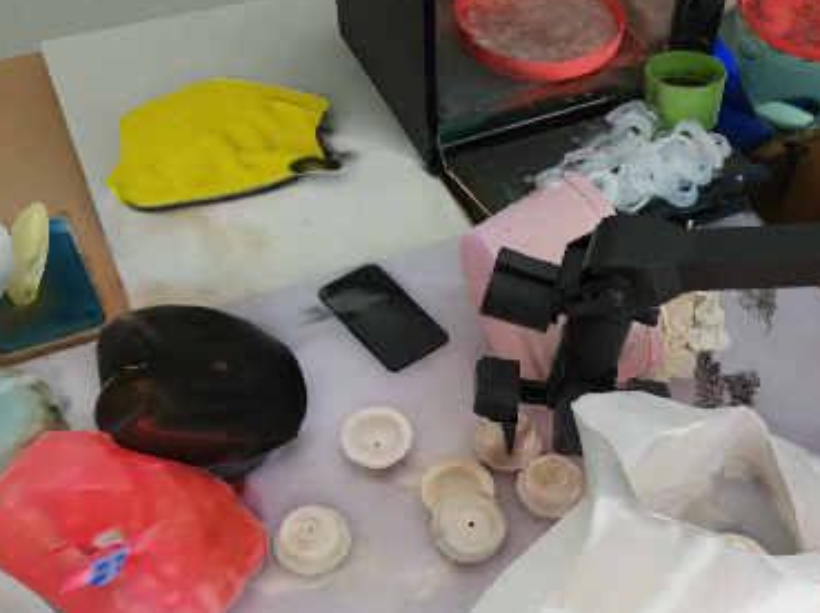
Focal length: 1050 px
Measured across, the red plastic bag seen at (150, 547) comes to 17 cm.
The width of the black pouch seen at (223, 383) is about 21 cm.
The actual distance between the yellow cloth seen at (232, 143) and the black pouch seen at (223, 383) is close to 43 cm.
Of the red plastic bag seen at (150, 547) and the yellow cloth seen at (232, 143), nearest the camera position is the red plastic bag.
